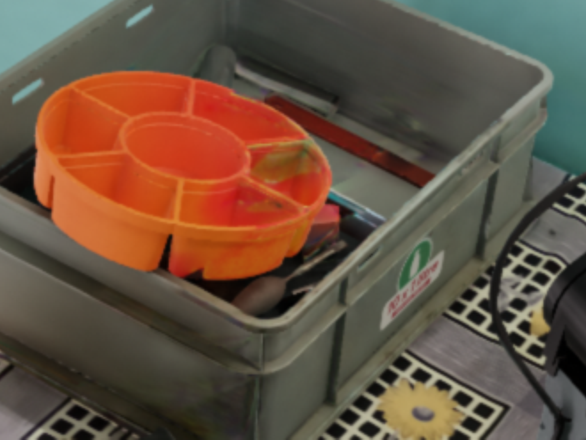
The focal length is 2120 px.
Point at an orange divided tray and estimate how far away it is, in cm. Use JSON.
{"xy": [253, 171], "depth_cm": 174.7}
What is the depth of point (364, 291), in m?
1.701
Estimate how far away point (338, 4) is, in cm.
200.6
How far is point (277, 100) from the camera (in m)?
2.064
